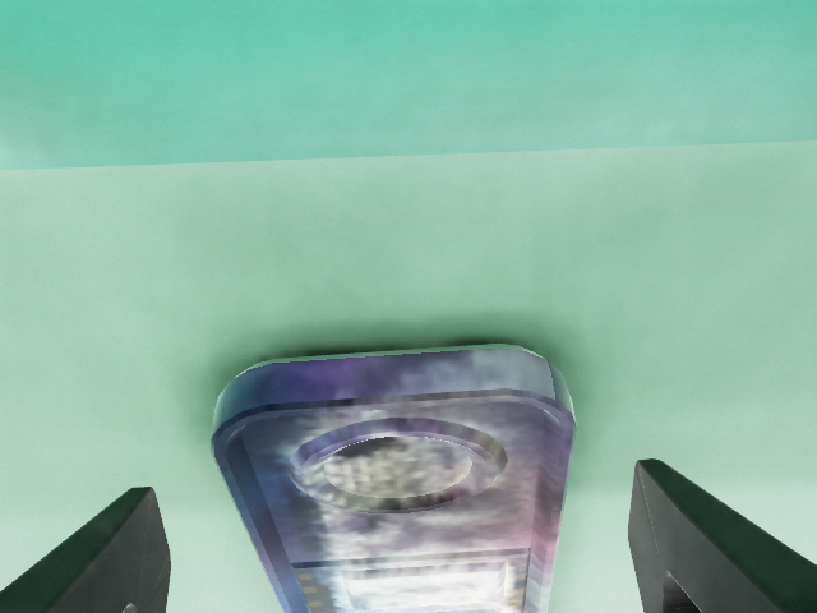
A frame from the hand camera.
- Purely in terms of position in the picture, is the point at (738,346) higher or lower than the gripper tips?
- higher
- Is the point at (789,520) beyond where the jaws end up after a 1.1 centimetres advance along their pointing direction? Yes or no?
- yes
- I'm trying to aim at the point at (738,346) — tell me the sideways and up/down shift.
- right by 4.4 centimetres, up by 2.1 centimetres
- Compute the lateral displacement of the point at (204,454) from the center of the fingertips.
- left by 2.8 centimetres
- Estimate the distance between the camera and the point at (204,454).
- around 12.7 centimetres
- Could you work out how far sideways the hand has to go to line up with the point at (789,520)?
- right by 7.0 centimetres
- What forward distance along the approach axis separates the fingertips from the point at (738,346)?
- around 0.6 centimetres
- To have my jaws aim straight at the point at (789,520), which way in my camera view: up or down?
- down
